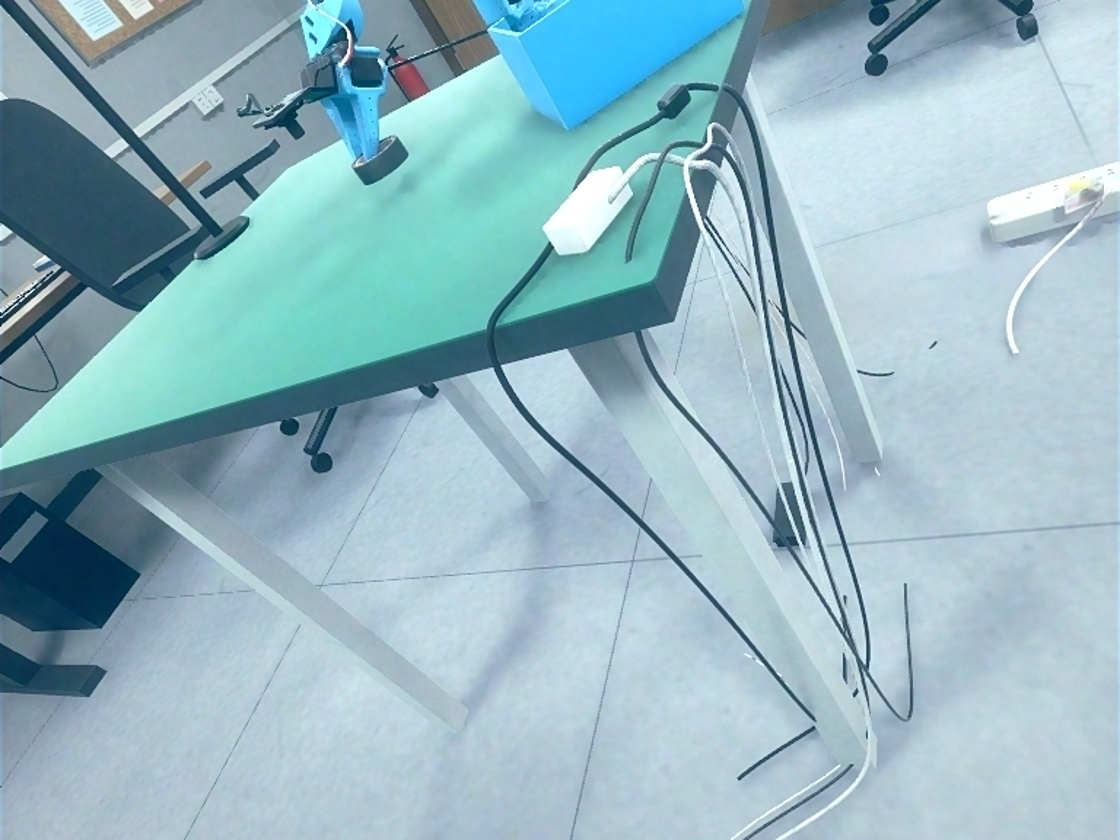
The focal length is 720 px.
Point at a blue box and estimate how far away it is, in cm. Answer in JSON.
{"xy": [570, 44], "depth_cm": 52.9}
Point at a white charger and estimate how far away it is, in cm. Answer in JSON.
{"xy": [585, 209], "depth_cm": 39.2}
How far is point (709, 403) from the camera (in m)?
1.426
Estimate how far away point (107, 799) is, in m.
1.504
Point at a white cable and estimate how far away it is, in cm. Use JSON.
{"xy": [719, 172], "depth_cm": 41.5}
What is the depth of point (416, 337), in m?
0.434
